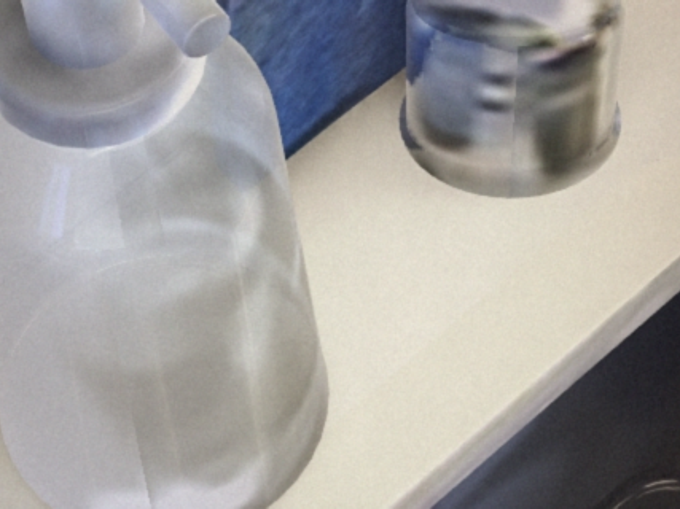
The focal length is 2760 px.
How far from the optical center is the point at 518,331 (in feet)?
1.917

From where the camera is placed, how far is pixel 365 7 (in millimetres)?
583

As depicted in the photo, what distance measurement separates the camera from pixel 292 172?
0.605 meters

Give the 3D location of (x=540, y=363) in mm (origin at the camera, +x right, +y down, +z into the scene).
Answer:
(42, 23, 581)

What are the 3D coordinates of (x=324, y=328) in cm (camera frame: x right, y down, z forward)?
(-0.3, 1.6, 58.5)

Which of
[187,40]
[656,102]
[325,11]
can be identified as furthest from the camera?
[656,102]

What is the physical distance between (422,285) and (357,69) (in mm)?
50

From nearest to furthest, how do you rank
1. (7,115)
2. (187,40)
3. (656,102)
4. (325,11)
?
(187,40) < (7,115) < (325,11) < (656,102)

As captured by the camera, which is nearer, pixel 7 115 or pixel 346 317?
pixel 7 115

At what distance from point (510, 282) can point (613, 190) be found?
0.033m

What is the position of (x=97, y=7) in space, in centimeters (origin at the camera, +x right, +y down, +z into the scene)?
(-3.9, -4.0, 44.3)

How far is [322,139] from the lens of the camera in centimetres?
60.9

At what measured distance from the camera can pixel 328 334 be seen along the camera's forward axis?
58.4cm

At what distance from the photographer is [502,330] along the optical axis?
1.918 ft

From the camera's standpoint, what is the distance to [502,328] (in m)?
0.585

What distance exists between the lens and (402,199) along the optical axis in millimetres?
601

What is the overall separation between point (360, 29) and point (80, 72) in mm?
142

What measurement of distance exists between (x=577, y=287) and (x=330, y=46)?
0.074m

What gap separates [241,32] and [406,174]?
0.070 meters

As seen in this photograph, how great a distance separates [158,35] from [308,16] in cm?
11.0

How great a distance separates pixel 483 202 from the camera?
601 mm

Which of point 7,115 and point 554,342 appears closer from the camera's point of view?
point 7,115

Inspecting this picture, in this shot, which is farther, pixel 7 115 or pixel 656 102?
pixel 656 102
